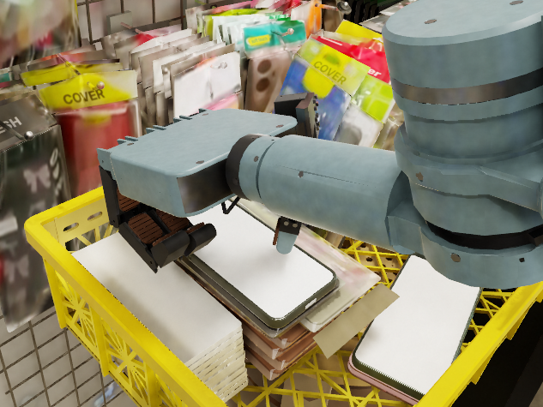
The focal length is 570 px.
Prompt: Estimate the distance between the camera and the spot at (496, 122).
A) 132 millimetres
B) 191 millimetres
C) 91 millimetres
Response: B

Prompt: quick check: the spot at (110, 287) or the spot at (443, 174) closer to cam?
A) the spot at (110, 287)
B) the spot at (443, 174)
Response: B

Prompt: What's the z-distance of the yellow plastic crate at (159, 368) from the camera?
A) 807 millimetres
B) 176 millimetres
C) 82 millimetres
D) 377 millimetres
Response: D

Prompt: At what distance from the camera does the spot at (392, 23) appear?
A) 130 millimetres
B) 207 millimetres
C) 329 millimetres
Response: B

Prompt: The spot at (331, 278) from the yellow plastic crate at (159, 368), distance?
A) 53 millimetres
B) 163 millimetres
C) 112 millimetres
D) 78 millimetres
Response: B

